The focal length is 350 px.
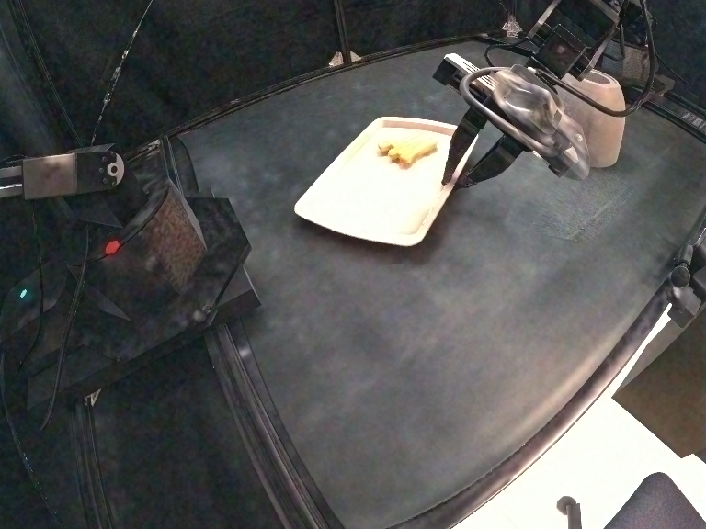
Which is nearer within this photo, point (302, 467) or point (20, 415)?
point (302, 467)

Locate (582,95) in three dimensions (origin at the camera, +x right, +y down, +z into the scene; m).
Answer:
(0.179, -0.132, 0.214)

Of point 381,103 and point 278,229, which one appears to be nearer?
point 278,229

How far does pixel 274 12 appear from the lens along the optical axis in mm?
601

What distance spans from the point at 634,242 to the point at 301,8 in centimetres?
75.7

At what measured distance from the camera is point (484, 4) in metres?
0.78

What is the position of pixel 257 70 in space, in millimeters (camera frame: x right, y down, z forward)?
(-199, -406, 646)

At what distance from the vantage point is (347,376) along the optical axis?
262 mm

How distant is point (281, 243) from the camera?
0.37 metres

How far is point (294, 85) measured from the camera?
2.231 ft

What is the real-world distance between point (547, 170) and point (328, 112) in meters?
0.37

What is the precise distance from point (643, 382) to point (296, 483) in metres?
0.99

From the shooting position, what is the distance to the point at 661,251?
0.937 ft

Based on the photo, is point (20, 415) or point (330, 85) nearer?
point (20, 415)

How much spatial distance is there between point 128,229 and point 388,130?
1.147 feet

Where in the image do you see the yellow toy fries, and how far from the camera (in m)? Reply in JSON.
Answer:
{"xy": [415, 141], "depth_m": 0.408}

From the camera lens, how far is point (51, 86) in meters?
0.41

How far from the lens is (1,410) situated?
217 mm
